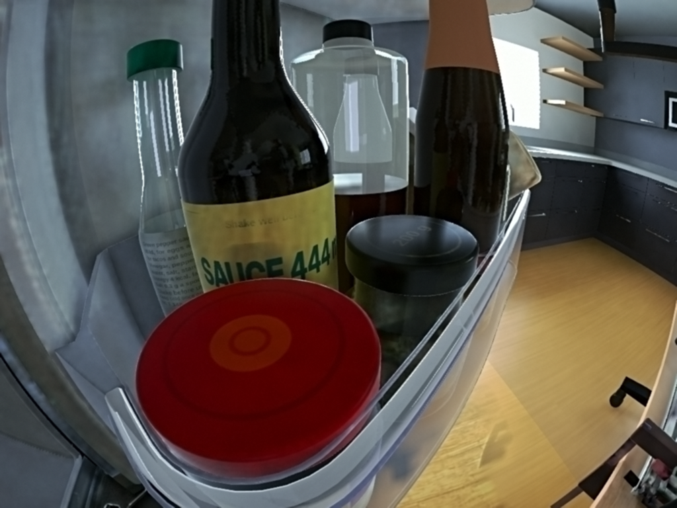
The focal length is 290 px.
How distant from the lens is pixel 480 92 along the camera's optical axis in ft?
0.392

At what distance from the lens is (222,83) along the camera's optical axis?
0.086m

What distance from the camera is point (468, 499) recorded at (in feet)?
2.231

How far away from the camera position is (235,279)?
0.101 m

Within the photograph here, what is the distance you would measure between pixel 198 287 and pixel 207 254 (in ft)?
0.181

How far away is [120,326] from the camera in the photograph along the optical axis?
0.424 ft

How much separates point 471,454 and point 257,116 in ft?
3.981

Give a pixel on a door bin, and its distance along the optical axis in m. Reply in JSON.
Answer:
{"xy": [378, 465], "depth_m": 0.045}

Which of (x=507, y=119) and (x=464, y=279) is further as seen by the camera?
(x=507, y=119)

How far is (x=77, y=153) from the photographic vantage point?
0.115 m

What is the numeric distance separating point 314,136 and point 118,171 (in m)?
0.134

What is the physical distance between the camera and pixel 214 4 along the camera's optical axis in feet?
0.248

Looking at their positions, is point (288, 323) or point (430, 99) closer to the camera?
point (288, 323)

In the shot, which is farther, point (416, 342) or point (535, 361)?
point (535, 361)

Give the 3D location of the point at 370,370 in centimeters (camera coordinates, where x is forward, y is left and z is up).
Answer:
(5.8, -0.7, -2.5)

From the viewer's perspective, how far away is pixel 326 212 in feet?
0.363

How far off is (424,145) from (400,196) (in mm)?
36

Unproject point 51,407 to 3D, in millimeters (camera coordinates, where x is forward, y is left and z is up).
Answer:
(89, 156, -83)
